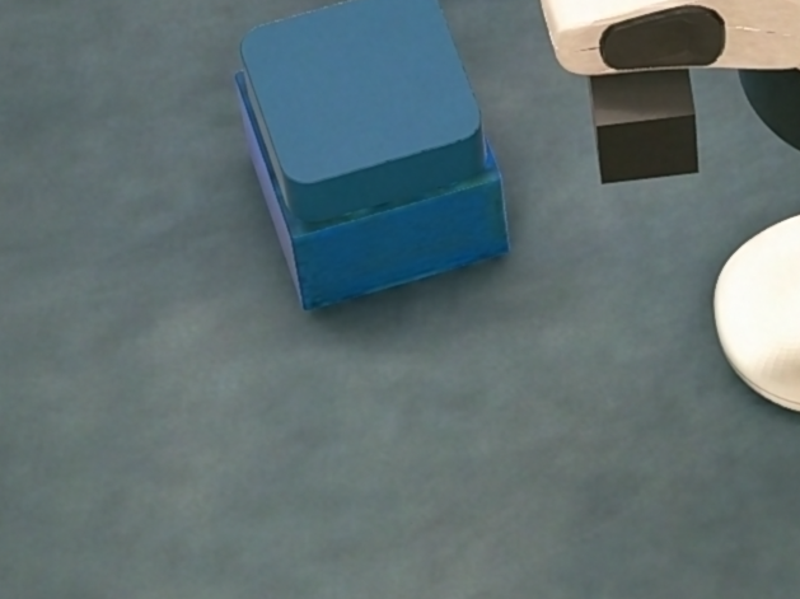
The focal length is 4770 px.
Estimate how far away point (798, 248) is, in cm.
133.7
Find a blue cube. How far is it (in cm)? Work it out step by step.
Location: (326, 111)
Edges: (329, 6), (409, 280)
Size in pixels = √((409 − 329)² + (280 − 6)²) = 285 px
Actual size ≈ 8.2 cm
Depth = focal length × actual size ÷ size in pixels = 4770 × 8.2 ÷ 285 = 137.2 cm
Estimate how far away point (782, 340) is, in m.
1.329
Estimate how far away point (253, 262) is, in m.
1.382
